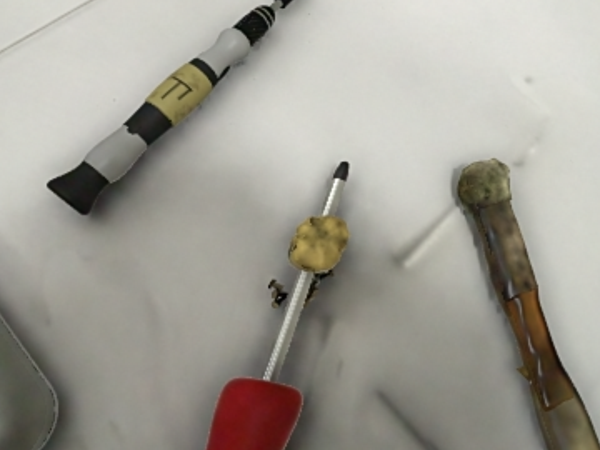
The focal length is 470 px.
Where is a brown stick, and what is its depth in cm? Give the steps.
Location: (579, 434)
Edges: (535, 414), (581, 398)
Size in the image = sqrt((581 - 535)**2 + (414 - 398)**2) = 49 px
True size ~ 1.7 cm
Distance from the camera = focal length * true size / size in the image = 470 * 1.7 / 49 = 16.3 cm
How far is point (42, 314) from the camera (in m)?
0.16
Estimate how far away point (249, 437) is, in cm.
13.1
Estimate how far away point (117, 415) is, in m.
0.15
